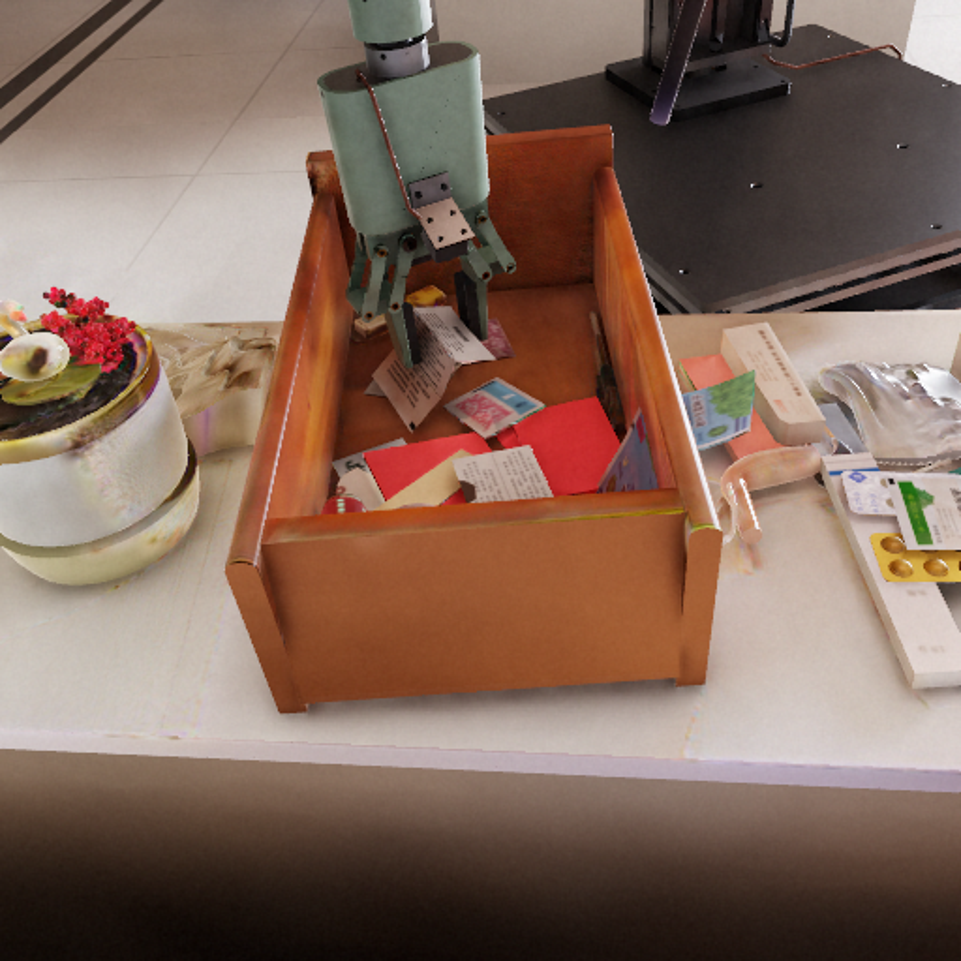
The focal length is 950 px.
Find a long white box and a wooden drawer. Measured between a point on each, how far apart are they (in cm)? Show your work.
Long white box: at (931, 629), depth ≈ 52.7 cm
Wooden drawer: at (584, 579), depth ≈ 48.1 cm
Offset in the image plane ≈ 20.0 cm
Depth offset = 52.7 − 48.1 = 4.6 cm
Distance = √(offset in the image plane² + depth offset²) = √(20.0² + 4.6²) = 20.5 cm
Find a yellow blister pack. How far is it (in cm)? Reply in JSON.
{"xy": [899, 565], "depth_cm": 55.4}
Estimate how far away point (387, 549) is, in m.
0.47
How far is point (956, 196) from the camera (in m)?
0.96
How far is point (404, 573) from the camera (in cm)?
47.8
